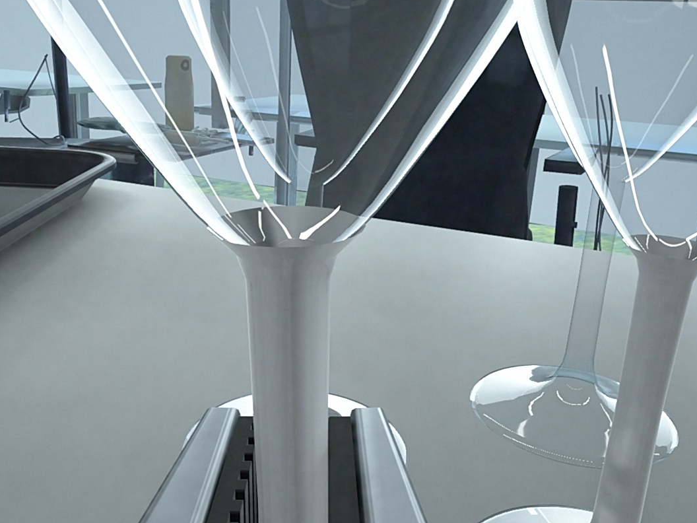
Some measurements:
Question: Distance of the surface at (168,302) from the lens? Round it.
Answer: 32 cm

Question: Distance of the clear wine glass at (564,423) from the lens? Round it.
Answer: 22 cm

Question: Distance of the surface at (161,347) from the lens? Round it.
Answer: 27 cm

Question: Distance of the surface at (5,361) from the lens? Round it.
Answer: 25 cm

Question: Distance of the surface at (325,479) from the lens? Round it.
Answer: 8 cm

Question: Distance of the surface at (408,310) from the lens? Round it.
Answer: 33 cm

